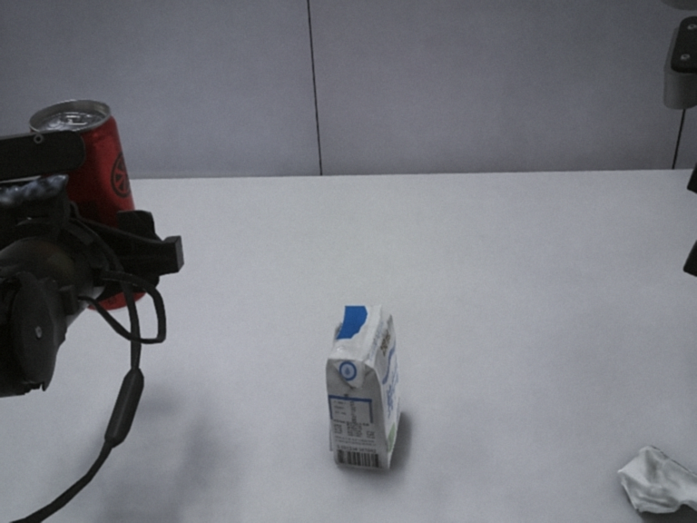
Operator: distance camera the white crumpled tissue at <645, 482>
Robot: 589 mm
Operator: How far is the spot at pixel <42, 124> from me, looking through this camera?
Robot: 571 mm
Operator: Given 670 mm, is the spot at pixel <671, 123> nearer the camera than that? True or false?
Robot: false
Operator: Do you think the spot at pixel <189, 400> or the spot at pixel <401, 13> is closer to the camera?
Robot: the spot at pixel <189, 400>
